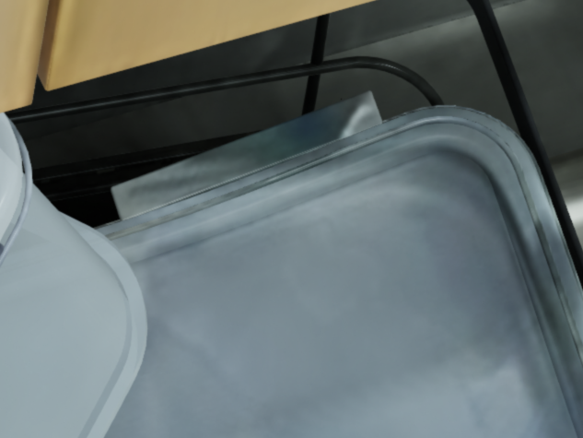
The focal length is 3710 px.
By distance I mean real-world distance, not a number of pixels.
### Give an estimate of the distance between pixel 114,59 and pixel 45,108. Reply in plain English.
They're about 20.1in apart.

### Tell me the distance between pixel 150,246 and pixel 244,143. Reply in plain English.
Approximately 1.6in.

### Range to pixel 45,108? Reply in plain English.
It's roughly 42.7in from the lens.

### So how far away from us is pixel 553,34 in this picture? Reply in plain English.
It's about 48.8in away.

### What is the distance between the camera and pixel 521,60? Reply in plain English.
Looks like 48.5in.

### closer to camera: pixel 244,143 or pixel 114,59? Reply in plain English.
That would be pixel 114,59.

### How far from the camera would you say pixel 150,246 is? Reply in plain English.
It's roughly 40.3in from the lens.

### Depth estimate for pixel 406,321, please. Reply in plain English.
I'd estimate 39.8in.

